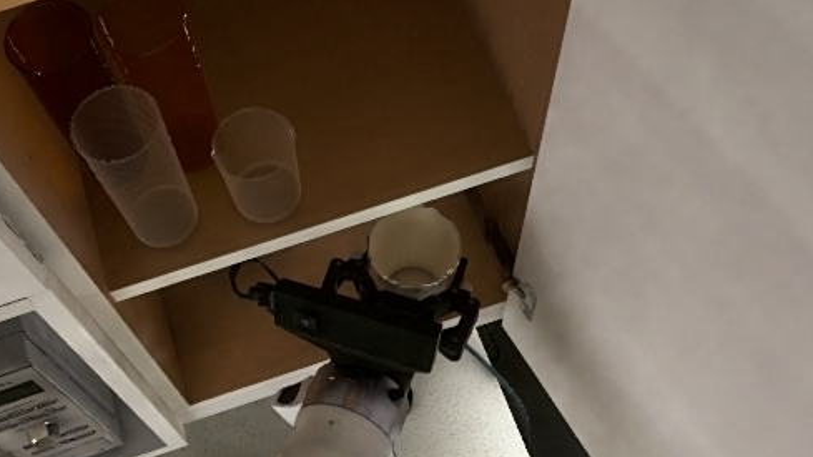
Query: Planning a pinch grasp: is the short drinking glass at (248,145) narrower than the 8.5 cm finger gap? Yes or no?
Result: Yes
Query: distance camera the short drinking glass at (248,145)
Round it.
Result: 73 cm
Query: Test: the clear drinking glass at (125,138) width greater than 2.6 cm? Yes or no?
Result: Yes
Query: How long does the short drinking glass at (248,145) measure from end to end? Round it.
Result: 9 cm
Query: The clear drinking glass at (125,138) is how far from the short drinking glass at (248,145)? Round it.
Result: 10 cm
